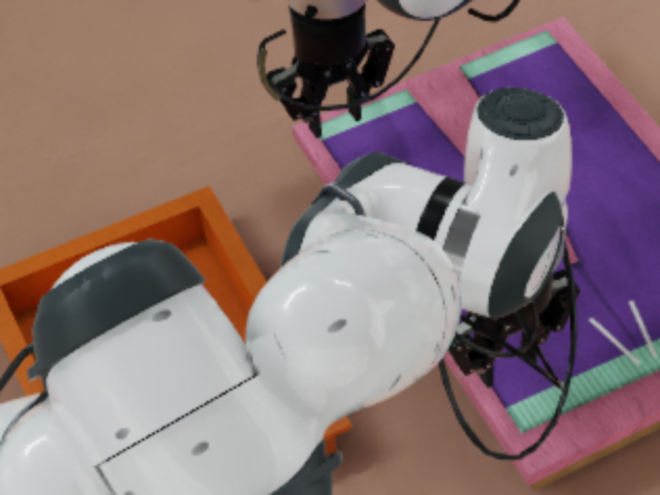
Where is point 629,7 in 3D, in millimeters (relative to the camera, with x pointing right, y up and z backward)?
(380, 305, -2080)

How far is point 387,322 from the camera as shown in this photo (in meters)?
0.978

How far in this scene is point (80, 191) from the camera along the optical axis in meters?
1.947

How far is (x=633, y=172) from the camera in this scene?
1800mm

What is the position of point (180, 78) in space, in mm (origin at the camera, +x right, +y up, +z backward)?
(-183, 208, -2052)

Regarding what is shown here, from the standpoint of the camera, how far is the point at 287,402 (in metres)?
0.970

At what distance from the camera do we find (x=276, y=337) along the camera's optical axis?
97.4cm

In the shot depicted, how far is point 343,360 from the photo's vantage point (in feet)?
3.165

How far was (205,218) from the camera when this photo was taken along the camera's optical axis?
1833 millimetres

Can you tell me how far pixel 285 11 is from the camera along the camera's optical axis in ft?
6.939

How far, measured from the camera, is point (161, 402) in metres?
0.932

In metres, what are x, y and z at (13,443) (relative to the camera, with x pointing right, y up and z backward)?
(-0.191, -0.119, -1.013)
